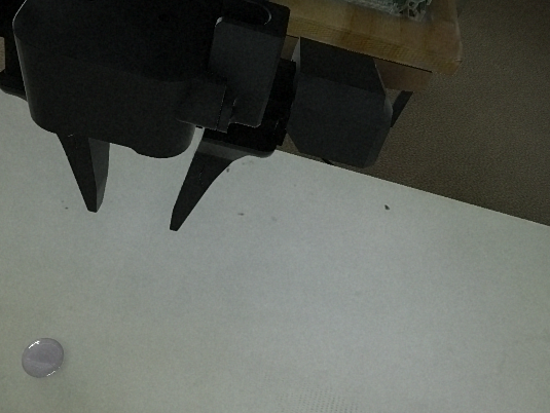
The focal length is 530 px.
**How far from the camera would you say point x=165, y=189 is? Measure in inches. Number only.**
13.3

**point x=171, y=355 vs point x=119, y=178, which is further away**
point x=119, y=178

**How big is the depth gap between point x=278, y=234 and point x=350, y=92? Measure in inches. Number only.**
5.6

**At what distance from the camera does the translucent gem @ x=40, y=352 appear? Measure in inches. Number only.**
10.0

